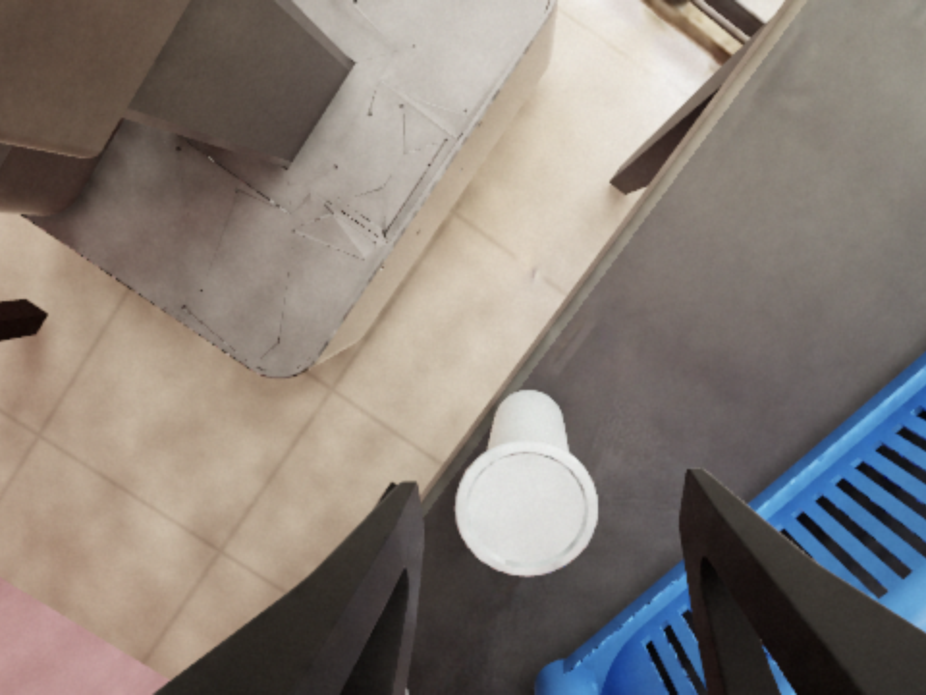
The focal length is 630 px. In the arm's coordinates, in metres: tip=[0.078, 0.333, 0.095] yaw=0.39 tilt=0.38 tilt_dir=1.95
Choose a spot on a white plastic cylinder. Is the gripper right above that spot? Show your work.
White plastic cylinder: pixel (531, 526)
Going straight down, the gripper lands at: (547, 461)
Offset right in the picture ~ -0.004 m
Offset up in the picture ~ -0.015 m
Picture right, in the arm's axes = (cos(yaw), sin(yaw)) = (cos(0.39), sin(0.39)) = (0.925, 0.380)
Picture up, in the arm's axes = (-sin(yaw), cos(yaw)) = (-0.380, 0.925)
Move = offset right * picture right + offset up * picture up = -0.004 * (0.925, 0.380) + (-0.015) * (-0.380, 0.925) = (0.002, -0.015) m
New position = tip + move = (0.078, 0.333) + (0.002, -0.015) = (0.080, 0.318) m
Distance to move = sqrt(0.002**2 + (-0.015)**2) = 0.015 m
Lined up (within 0.02 m)? 0.015 < 0.02, so yes
